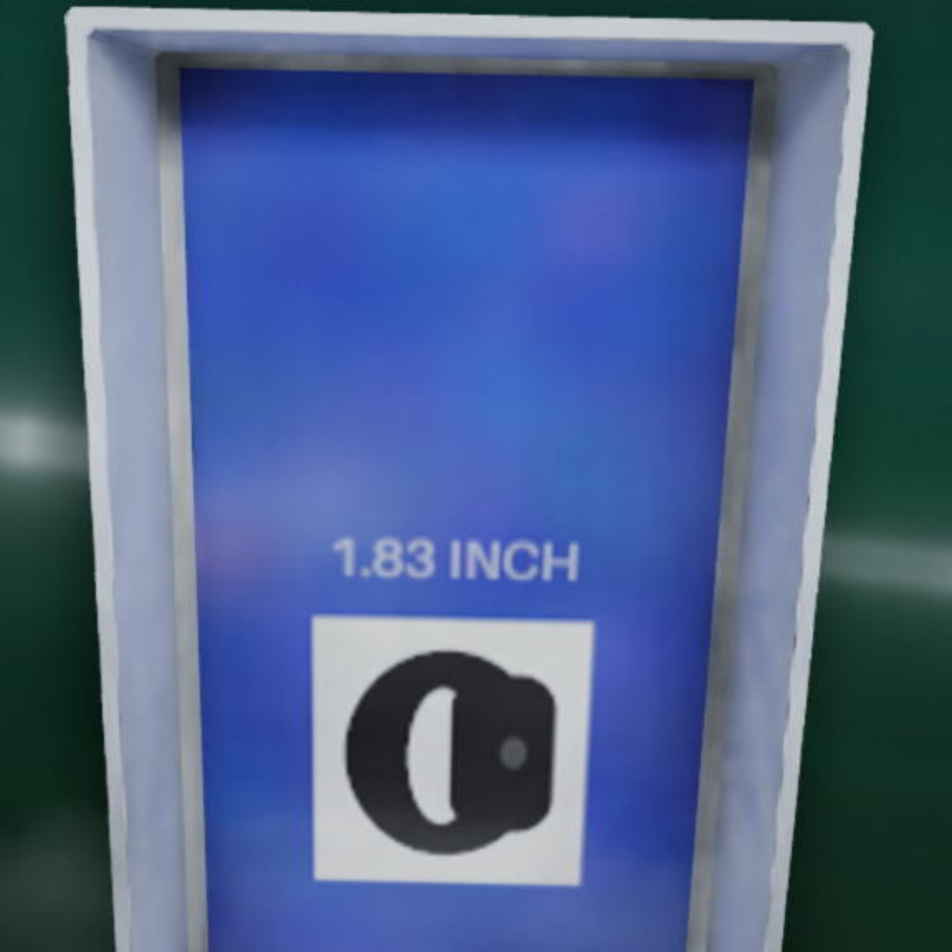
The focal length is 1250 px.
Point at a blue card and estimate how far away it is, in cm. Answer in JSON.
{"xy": [458, 298], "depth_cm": 13.6}
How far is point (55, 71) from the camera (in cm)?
13.4
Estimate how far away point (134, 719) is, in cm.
12.9
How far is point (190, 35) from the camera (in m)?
0.111
